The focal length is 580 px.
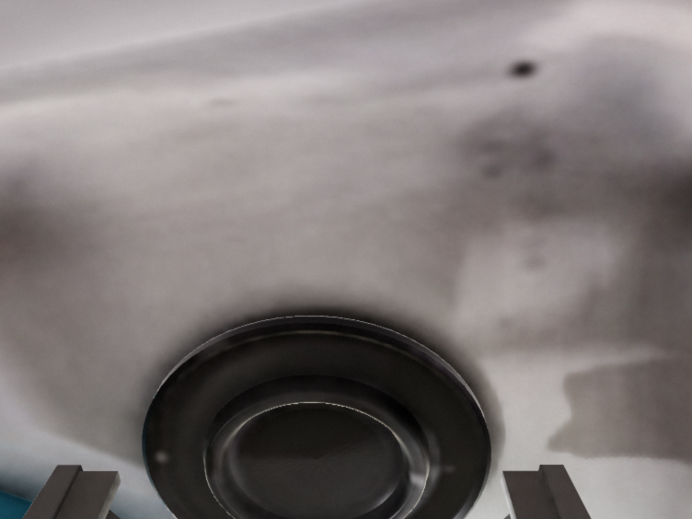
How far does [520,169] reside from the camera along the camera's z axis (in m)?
0.106

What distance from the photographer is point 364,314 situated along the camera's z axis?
4.78 inches

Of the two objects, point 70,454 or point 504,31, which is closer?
point 504,31

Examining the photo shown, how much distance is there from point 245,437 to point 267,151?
6.9 centimetres

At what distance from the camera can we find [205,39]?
0.066 metres

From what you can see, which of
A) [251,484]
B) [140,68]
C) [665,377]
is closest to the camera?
[140,68]

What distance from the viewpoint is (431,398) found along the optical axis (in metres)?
0.125

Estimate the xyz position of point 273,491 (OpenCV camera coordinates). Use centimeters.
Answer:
(-1.8, 5.7, 14.1)

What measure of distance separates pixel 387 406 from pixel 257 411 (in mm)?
28

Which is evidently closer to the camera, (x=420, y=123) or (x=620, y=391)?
(x=420, y=123)

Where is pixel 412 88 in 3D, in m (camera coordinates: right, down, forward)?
(0.010, -0.026, 0.090)

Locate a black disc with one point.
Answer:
(332, 451)

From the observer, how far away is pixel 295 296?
4.71 inches

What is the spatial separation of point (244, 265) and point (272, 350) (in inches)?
0.74

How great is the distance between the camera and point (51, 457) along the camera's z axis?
142 mm

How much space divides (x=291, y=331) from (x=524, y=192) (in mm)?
53

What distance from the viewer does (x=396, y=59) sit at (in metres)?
0.082

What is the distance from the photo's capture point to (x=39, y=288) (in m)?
0.118
